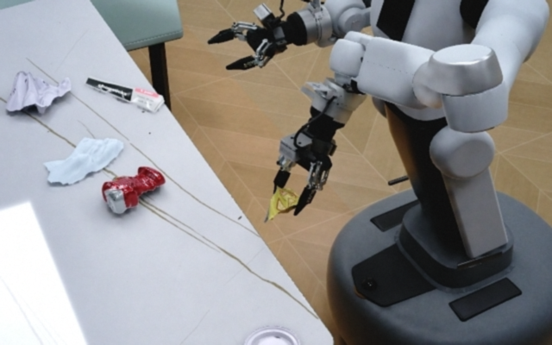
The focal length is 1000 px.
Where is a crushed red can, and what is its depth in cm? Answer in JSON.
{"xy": [149, 178], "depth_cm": 191.6}
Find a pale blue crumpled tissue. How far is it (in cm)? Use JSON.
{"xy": [100, 153], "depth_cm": 199.6}
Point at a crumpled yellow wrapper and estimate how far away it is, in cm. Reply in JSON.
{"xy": [279, 205], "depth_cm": 181.4}
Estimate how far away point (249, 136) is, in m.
3.257
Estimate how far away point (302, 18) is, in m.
2.082
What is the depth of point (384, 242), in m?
2.497
